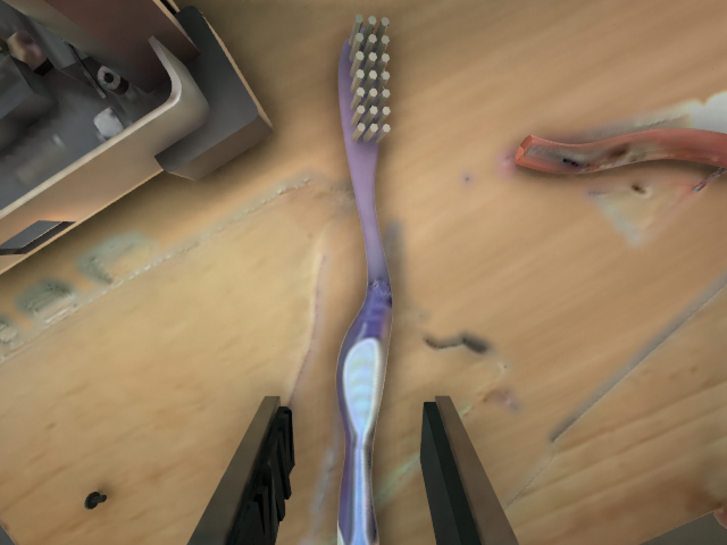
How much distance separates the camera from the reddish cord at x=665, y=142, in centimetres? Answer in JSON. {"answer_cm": 7.9}
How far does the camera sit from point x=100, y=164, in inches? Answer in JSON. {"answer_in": 2.6}
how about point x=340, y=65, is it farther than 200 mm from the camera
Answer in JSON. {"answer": false}
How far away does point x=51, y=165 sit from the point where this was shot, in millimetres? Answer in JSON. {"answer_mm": 84}
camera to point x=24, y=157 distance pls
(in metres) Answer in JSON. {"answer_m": 0.084}
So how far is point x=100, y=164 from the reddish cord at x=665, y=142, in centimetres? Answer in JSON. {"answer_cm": 13.0}
